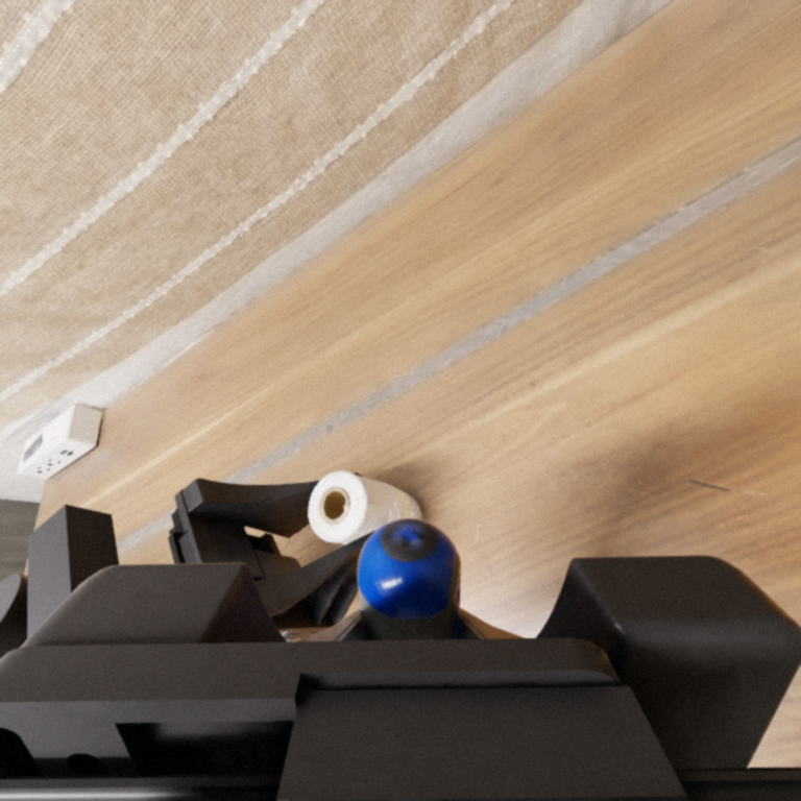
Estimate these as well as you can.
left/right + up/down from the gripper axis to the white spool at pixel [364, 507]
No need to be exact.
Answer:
Shift 3 cm left and 3 cm down.
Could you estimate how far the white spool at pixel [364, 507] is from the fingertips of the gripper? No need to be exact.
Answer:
11 cm from the fingertips.
